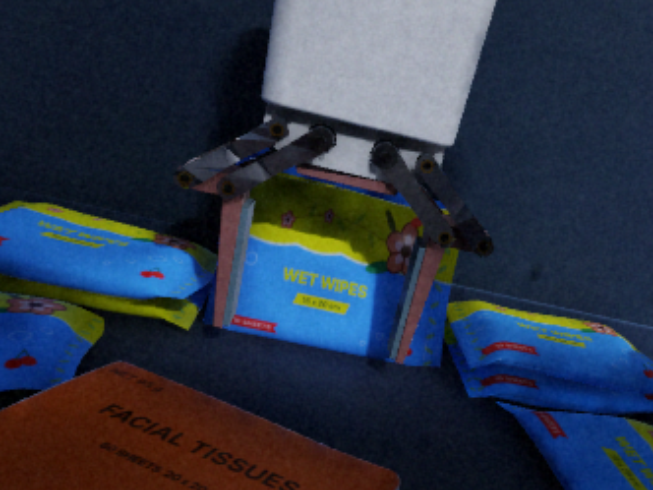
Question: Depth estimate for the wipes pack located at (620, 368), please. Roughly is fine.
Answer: roughly 33 centimeters

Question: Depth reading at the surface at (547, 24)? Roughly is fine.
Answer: roughly 35 centimeters

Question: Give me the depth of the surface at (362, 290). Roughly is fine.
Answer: roughly 33 centimeters

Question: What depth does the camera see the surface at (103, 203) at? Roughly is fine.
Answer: roughly 40 centimeters

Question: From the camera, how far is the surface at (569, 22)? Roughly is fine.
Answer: roughly 35 centimeters

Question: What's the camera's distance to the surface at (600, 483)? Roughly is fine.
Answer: roughly 24 centimeters

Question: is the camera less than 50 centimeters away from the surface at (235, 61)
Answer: yes

